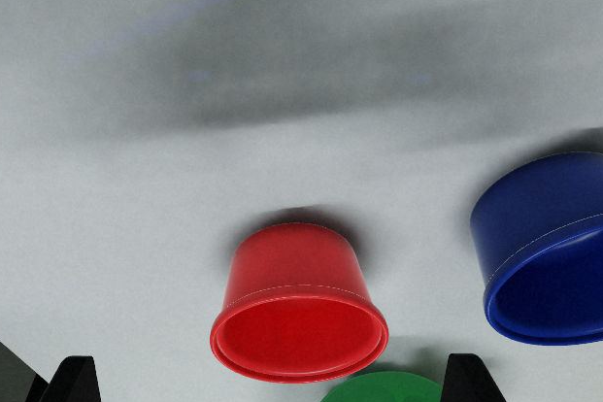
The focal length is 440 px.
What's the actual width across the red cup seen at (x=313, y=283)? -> around 57 millimeters
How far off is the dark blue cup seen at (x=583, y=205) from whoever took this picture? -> around 141 millimeters
